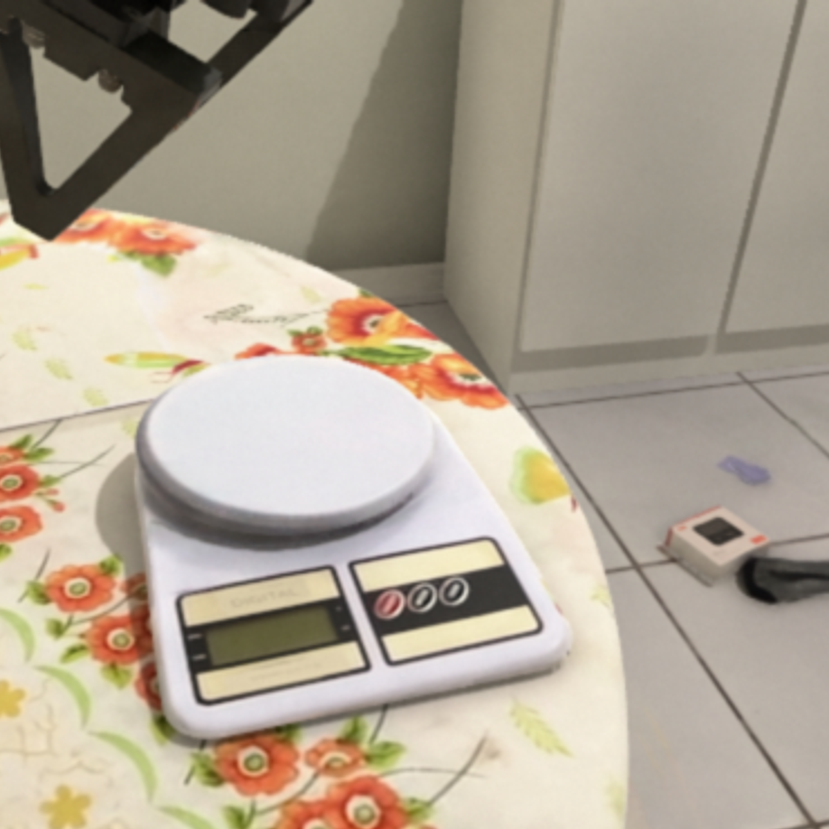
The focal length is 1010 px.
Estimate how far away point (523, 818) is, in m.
0.343
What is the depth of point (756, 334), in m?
1.936
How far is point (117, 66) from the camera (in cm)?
24.7
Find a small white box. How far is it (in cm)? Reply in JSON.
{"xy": [706, 552], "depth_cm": 147.3}
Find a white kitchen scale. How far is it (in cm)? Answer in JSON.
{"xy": [252, 559], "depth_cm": 42.2}
